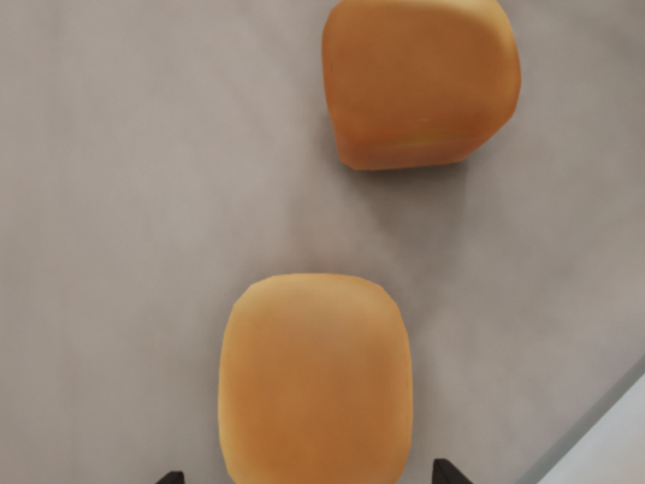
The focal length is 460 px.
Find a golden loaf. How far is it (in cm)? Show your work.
Position in the image: (313, 432)
Endpoints: (219, 393), (412, 393)
Size in pixels = 412 - 219 = 193 px
Real size: about 4.6 cm
Distance from the camera = focal length * real size / size in pixels = 460 * 4.6 / 193 = 11.0 cm
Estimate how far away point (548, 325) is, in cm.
15.7
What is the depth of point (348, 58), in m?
0.12
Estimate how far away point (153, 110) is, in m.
0.17
